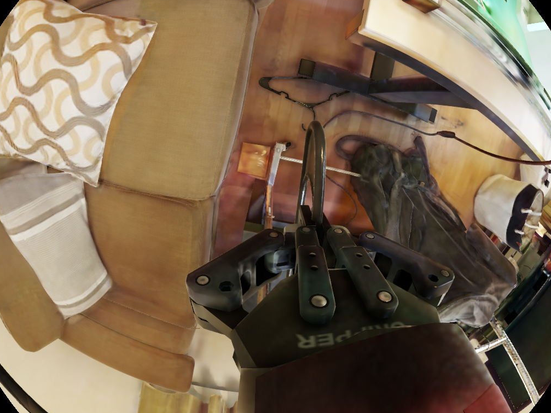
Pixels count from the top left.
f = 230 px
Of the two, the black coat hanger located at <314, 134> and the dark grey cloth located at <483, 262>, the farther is the dark grey cloth.
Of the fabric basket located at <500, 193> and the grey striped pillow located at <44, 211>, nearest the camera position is the grey striped pillow.
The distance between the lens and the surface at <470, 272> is 48.7 cm.
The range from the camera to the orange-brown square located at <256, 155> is 94.1 cm.
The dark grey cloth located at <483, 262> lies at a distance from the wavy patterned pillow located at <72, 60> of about 120.9 cm.
